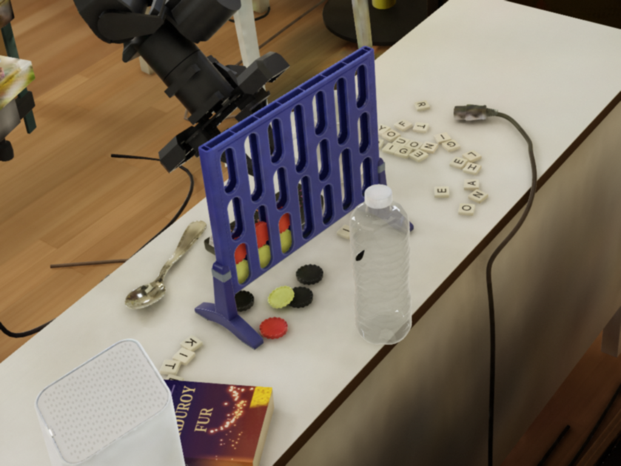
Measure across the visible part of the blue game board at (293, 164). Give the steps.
True span ≈ 30.3 cm
Edges: (211, 270), (374, 61)
Span in pixels = √((374 - 211)² + (270 - 61)²) = 265 px
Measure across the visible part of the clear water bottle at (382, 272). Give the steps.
True span ≈ 6.0 cm
Edges: (353, 274), (409, 271)
Span in pixels = √((409 - 353)² + (274 - 271)²) = 56 px
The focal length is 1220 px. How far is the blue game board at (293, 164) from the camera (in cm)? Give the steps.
Depth = focal length · true span / span in pixels = 1220 · 30.3 / 265 = 139.5 cm
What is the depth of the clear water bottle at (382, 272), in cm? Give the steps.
Depth = focal length · true span / span in pixels = 1220 · 6.0 / 56 = 130.7 cm
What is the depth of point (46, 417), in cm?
104.1
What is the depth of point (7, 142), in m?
1.750
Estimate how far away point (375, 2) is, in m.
3.178
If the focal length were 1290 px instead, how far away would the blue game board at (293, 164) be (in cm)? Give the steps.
Depth = focal length · true span / span in pixels = 1290 · 30.3 / 265 = 147.5 cm
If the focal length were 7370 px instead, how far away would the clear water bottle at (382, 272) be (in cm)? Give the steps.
Depth = focal length · true span / span in pixels = 7370 · 6.0 / 56 = 789.6 cm
